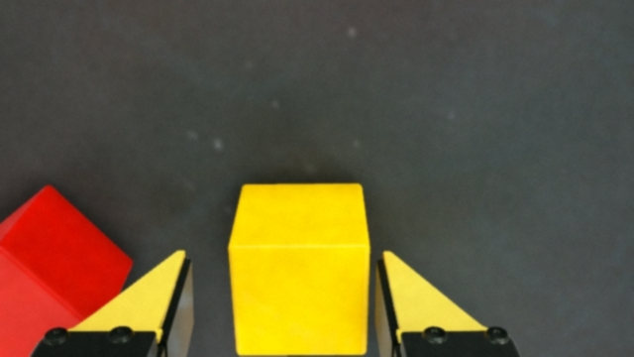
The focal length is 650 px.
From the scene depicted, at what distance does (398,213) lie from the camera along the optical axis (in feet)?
0.55

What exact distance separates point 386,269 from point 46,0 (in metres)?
0.10

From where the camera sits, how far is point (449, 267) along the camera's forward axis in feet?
0.57

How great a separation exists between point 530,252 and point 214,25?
0.10 metres

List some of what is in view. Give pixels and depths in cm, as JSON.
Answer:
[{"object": "yellow cube", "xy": [284, 257], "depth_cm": 13.8}]

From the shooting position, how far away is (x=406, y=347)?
0.369 feet

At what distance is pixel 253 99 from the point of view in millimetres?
154

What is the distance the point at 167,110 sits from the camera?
155 millimetres

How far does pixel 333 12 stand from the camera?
14.5 centimetres

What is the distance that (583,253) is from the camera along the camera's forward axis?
0.17m

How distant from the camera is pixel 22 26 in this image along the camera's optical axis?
146 millimetres

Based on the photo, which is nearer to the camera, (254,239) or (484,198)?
(254,239)

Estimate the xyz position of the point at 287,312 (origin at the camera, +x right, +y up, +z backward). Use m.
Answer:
(-0.006, -0.030, -0.144)

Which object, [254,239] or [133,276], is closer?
[254,239]

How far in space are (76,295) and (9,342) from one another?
0.062 ft

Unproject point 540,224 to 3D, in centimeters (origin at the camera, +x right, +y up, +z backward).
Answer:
(5.8, -1.2, -16.9)

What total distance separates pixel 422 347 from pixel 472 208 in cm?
6.2
